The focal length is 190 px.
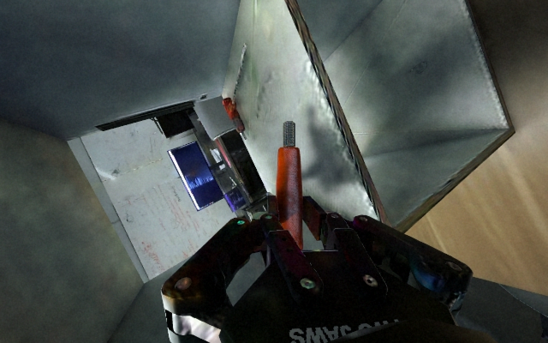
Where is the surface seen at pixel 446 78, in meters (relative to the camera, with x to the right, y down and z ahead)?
(0.292, -0.157, 0.318)

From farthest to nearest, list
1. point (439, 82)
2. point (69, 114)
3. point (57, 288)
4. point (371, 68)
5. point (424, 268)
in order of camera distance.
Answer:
point (371, 68) > point (439, 82) > point (69, 114) > point (57, 288) > point (424, 268)

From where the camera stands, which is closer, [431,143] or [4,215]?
[4,215]

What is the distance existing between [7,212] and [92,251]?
0.108 m

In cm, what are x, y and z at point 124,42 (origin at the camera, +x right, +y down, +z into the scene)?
(-15.8, -13.6, 19.9)

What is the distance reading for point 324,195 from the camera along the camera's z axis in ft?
0.774

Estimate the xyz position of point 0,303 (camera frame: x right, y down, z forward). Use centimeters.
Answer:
(-20.6, 9.9, 14.2)

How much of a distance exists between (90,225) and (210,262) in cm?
31.7

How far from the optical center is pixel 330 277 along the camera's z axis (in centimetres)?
8.1

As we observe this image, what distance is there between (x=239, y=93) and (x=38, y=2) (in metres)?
0.225

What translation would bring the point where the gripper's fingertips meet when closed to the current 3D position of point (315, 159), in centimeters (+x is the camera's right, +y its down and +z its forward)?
(3.5, -4.5, 4.8)

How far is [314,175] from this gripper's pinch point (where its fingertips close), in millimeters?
79

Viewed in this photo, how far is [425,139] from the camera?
38.5 cm

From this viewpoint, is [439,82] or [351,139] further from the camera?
[439,82]

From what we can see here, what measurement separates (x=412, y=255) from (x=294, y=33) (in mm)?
186

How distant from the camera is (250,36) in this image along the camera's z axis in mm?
227

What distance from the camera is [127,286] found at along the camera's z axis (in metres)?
0.295

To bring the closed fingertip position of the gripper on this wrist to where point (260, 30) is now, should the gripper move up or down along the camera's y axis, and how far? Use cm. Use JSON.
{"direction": "up", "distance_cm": 18.4}

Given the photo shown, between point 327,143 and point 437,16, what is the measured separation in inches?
12.37

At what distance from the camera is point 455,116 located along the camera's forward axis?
0.329 m

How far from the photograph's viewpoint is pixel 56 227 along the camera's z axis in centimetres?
22.1

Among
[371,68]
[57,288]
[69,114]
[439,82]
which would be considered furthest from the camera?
[371,68]

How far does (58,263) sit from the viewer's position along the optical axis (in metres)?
0.202

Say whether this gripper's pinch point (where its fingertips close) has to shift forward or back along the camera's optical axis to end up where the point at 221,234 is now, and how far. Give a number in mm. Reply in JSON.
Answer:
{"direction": "back", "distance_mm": 69}

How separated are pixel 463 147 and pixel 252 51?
1.127 feet

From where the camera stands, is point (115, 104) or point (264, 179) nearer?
point (115, 104)

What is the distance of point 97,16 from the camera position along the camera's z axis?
0.164 metres
